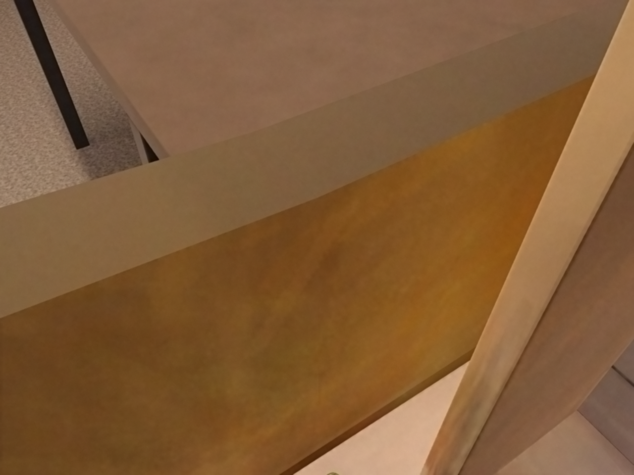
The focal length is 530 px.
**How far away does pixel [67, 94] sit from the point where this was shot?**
Pixel [67, 94] sits about 131.6 cm away.

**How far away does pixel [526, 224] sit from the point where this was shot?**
Pixel [526, 224] sits about 17.6 cm away.

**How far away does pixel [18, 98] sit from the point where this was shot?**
Pixel [18, 98] sits about 159.1 cm away.

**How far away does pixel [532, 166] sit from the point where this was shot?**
Pixel [532, 166] sits about 15.1 cm away.

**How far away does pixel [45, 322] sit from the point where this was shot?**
Pixel [45, 322] sits about 8.8 cm away.

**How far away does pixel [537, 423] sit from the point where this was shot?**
Pixel [537, 423] sits about 17.4 cm away.

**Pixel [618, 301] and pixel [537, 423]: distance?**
Close to 7.1 cm.

